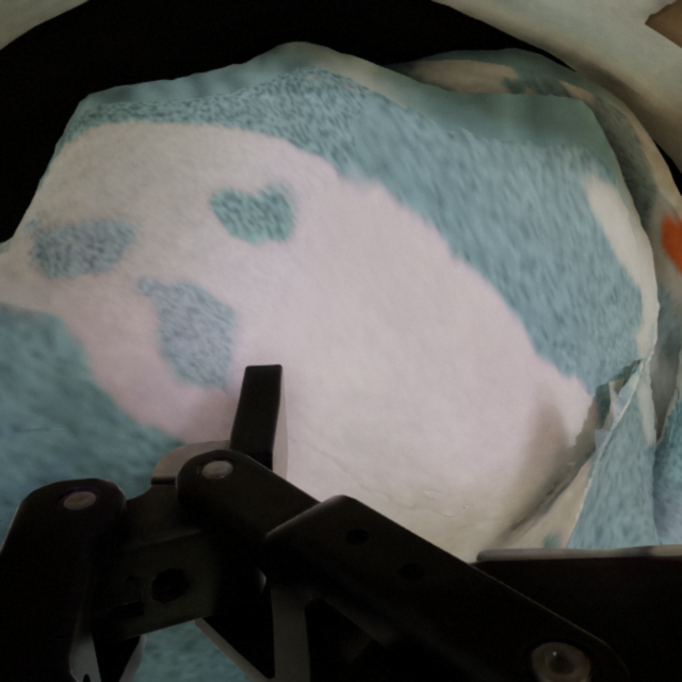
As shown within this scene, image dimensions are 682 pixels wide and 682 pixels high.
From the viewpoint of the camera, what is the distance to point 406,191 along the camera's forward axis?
22.2cm

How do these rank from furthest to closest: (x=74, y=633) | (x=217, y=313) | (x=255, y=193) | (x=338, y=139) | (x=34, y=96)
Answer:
(x=34, y=96)
(x=338, y=139)
(x=255, y=193)
(x=217, y=313)
(x=74, y=633)

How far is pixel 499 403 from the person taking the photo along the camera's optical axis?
7.40 inches

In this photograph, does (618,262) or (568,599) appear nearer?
(568,599)

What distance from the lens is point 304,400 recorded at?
17.6 cm

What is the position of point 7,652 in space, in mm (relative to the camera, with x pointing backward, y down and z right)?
(-81, 32, -34)

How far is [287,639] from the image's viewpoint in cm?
9.8

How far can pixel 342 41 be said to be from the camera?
274 millimetres

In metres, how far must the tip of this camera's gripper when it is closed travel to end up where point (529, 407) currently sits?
0.029

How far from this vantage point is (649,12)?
0.201 meters

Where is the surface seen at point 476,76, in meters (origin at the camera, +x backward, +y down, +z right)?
(-0.267, -0.090, 0.046)

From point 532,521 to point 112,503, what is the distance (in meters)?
0.120

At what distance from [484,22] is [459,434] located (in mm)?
157

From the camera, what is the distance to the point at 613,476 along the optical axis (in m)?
0.246

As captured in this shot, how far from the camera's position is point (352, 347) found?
0.594 feet

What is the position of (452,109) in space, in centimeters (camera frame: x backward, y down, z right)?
(-24.3, -7.2, 3.4)

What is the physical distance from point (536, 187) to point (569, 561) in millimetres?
158

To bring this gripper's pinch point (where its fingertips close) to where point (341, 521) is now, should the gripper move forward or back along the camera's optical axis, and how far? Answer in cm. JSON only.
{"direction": "back", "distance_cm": 7.8}

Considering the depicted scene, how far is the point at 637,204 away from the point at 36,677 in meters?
0.235

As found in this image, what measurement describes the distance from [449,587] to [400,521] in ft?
0.343

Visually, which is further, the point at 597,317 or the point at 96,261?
the point at 597,317

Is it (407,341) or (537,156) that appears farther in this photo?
(537,156)

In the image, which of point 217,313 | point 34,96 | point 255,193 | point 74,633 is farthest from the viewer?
point 34,96

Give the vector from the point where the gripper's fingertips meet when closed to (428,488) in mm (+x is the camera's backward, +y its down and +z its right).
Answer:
(-5, 27, -12)

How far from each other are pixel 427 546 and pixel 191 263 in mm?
115

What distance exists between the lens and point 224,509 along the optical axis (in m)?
0.104

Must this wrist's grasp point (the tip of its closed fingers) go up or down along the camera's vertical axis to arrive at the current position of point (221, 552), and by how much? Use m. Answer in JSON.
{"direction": "down", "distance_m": 0.024}
